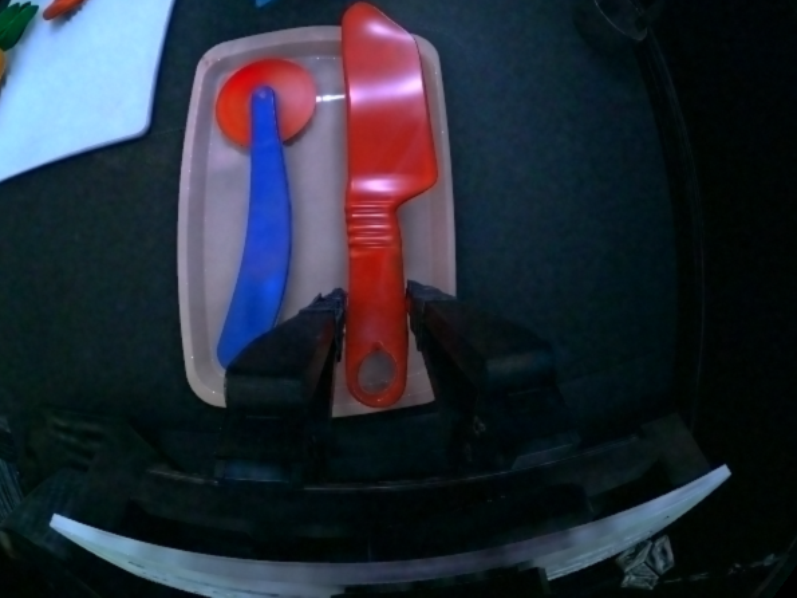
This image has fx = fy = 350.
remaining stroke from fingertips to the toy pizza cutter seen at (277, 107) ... 7.9 centimetres
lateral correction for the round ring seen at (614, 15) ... Right
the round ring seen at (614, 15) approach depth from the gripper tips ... 15.2 centimetres
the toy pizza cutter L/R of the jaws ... Left
